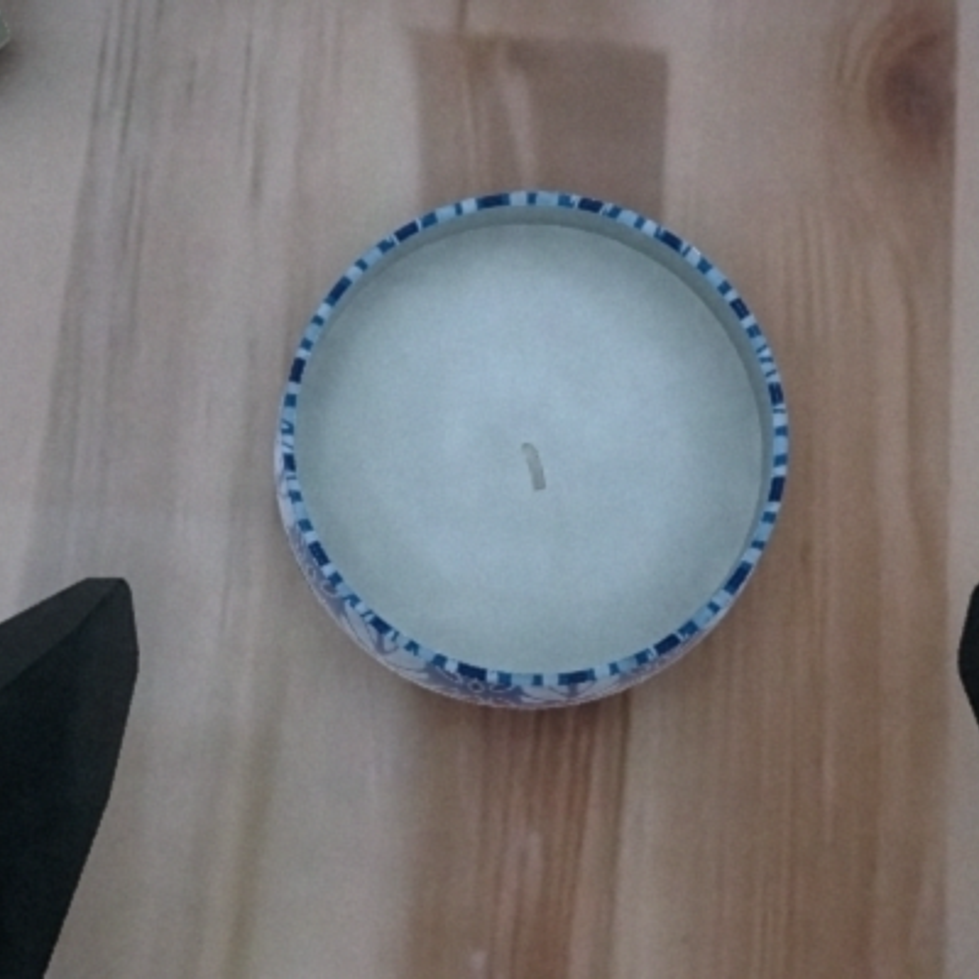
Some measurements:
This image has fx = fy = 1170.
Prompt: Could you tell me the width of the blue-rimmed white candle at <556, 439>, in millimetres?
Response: 58 mm.

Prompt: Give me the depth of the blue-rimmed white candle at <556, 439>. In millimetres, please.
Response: 141 mm.

